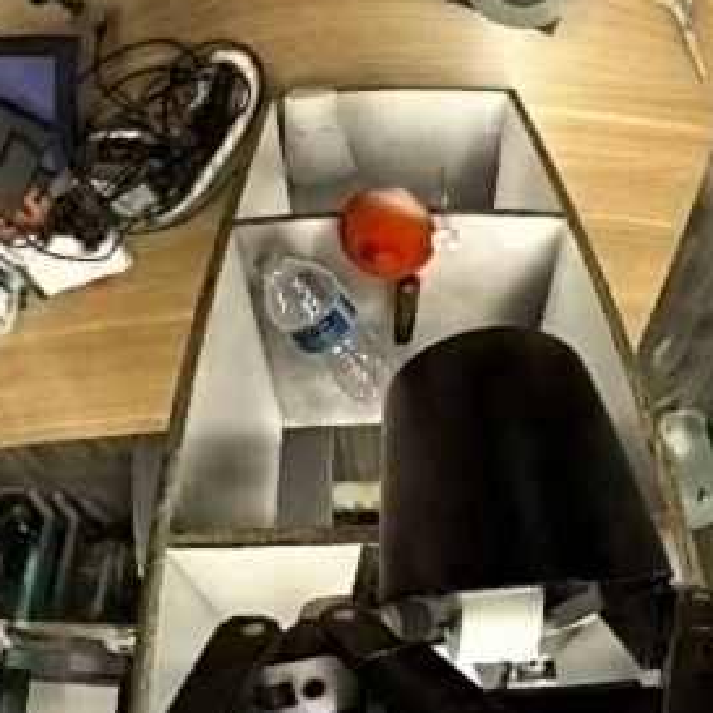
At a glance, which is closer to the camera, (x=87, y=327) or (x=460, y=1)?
(x=460, y=1)

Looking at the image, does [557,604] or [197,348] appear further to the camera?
[197,348]

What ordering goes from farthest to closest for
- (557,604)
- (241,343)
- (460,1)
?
1. (460,1)
2. (241,343)
3. (557,604)

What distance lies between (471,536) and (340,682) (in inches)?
1.70

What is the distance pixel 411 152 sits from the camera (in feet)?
2.540

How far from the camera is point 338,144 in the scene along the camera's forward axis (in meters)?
0.700

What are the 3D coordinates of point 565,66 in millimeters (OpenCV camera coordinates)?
(253, -387, 680)

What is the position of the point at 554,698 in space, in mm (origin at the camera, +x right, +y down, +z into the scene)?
(34, 56, 84)

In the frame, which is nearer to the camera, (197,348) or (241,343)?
(197,348)

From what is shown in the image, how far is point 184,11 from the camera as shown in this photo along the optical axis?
0.634 m

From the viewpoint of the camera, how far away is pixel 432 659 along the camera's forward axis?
3.45 inches

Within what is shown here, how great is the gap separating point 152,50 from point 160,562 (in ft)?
2.117

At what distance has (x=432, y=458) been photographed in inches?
4.54

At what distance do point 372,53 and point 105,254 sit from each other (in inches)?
19.91

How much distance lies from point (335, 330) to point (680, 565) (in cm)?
34.0

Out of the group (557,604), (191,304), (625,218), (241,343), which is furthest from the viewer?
(191,304)

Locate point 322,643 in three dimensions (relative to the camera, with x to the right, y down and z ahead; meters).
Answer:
(-0.008, 0.058, 0.110)

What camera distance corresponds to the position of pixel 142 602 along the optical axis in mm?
285

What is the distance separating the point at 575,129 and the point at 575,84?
0.068m

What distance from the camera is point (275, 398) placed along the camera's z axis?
68.0 cm

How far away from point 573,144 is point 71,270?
0.784 m

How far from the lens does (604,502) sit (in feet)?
0.318

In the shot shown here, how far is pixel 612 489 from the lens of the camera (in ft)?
0.330
